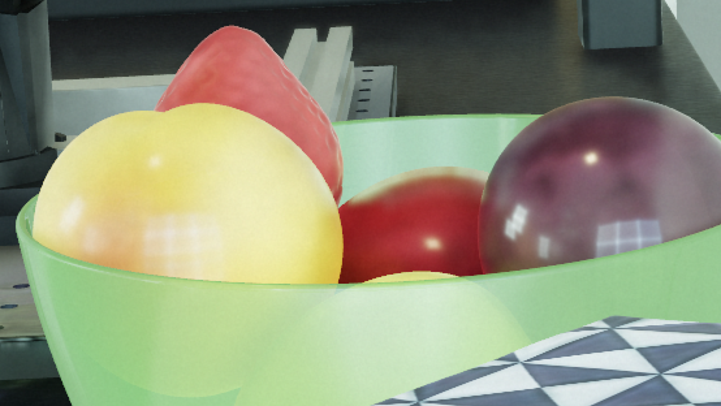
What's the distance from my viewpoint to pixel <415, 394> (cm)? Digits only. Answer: 38.0
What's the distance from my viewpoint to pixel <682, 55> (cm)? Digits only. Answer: 127.4
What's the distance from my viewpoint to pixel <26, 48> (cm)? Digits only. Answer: 89.4
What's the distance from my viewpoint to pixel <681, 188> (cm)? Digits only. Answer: 47.2
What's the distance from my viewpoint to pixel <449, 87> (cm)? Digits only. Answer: 122.1
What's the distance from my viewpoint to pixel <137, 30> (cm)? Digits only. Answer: 145.6
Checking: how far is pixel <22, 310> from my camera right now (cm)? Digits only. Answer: 80.6
